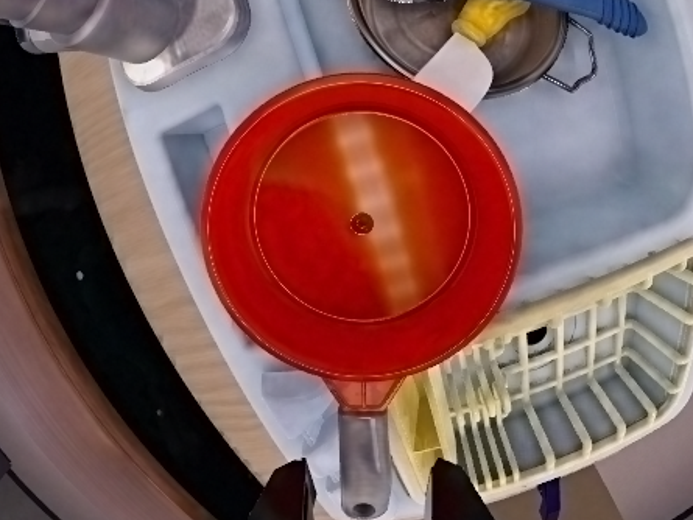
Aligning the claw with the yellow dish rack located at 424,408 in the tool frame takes 3.0cm right and 3.3cm down.
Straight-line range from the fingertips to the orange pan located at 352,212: 9.2cm.
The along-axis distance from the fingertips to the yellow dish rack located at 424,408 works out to 7.4cm.
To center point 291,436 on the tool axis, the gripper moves 3.3cm left and 1.3cm down.
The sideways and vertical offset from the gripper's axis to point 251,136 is 3.3cm left and 10.6cm up.
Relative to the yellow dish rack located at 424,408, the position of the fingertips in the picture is lower.
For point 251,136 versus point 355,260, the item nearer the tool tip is point 355,260.
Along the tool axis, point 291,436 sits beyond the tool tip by 3.2cm.
